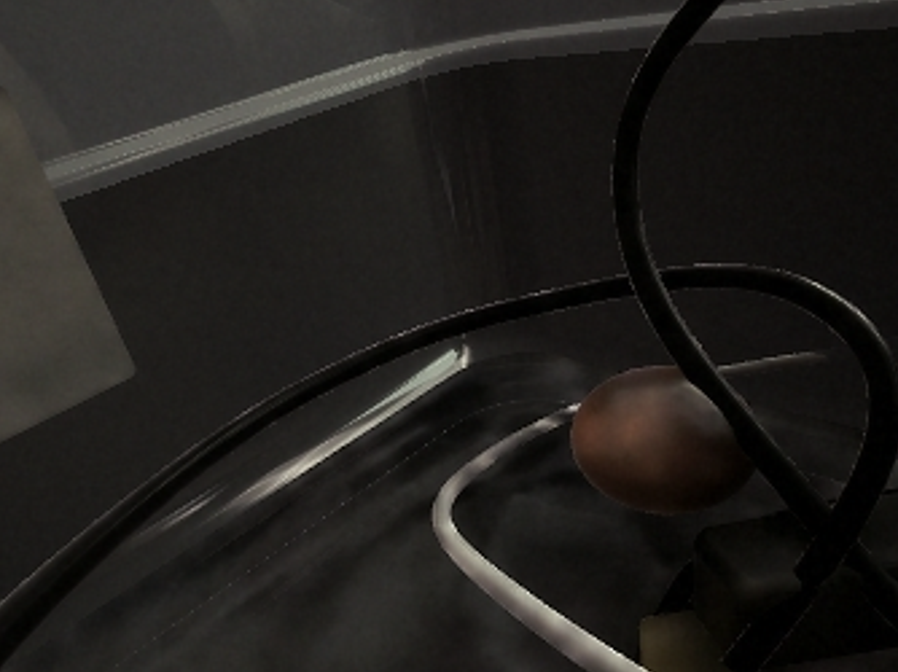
Operator: would the ball be more than 5.7 centimetres across
Robot: No
Operator: depth from camera for the ball
Use centimetres.
Robot: 12.7 centimetres
